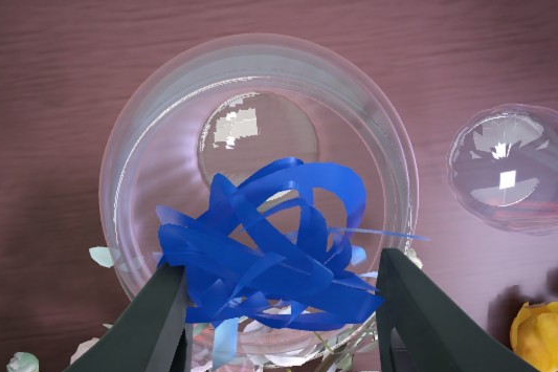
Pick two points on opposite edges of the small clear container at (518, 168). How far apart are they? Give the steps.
True span ≈ 6.7 cm
Edge pixels: (518, 104), (518, 234)
Span in the image = 234 - 104 = 130 px
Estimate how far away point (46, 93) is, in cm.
35.6
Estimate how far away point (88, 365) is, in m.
0.08
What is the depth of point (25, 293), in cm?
37.5
